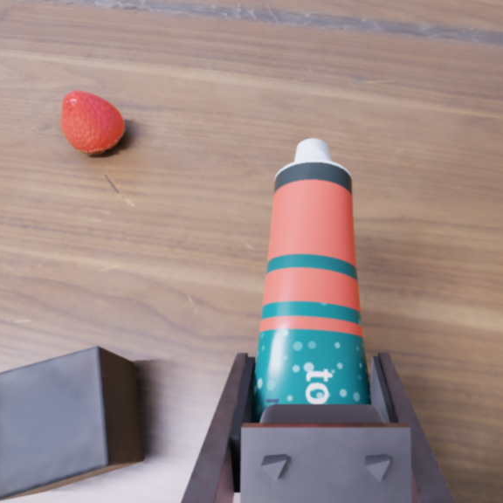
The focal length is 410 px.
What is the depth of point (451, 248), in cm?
28.1
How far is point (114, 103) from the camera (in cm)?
33.4
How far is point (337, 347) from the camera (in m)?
0.15
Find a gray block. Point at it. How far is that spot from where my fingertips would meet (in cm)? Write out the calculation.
Where the fingertips would meet: at (312, 379), depth ≈ 16.3 cm
Gray block: at (78, 431), depth ≈ 18.9 cm
Forward = object depth - fingertip depth = 18.9 - 16.3 = 2.6 cm
Right of the fingertips ≈ -10.7 cm
Down from the fingertips ≈ 3.2 cm
Straight-line distance = sqrt(forward^2 + right^2 + down^2) = sqrt(2.6^2 + (-10.7)^2 + 3.2^2) = 11.5 cm
